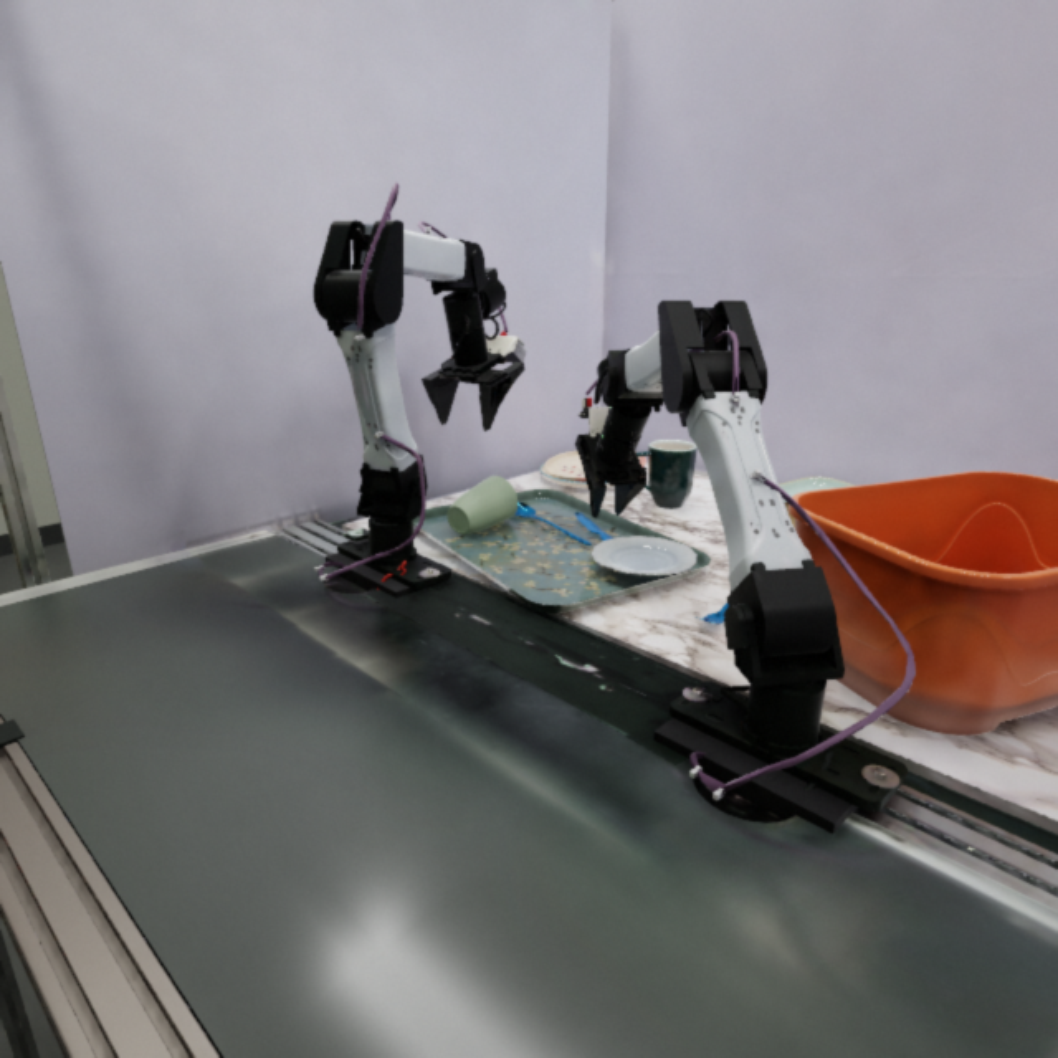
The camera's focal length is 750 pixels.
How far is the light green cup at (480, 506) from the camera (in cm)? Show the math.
Physical size ~ 12.0 cm
Edges: (449, 522), (514, 490)
Size in pixels = sqrt((514 - 449)**2 + (522 - 490)**2) = 72 px
Depth = focal length * physical size / size in pixels = 750 * 12.0 / 72 = 125.0 cm
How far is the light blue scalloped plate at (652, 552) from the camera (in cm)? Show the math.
Physical size ~ 14.6 cm
Edges: (593, 557), (695, 557)
Size in pixels = 695 - 593 = 102 px
Depth = focal length * physical size / size in pixels = 750 * 14.6 / 102 = 107.4 cm
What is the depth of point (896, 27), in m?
1.175
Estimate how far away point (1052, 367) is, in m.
1.130
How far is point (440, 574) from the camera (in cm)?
102.9
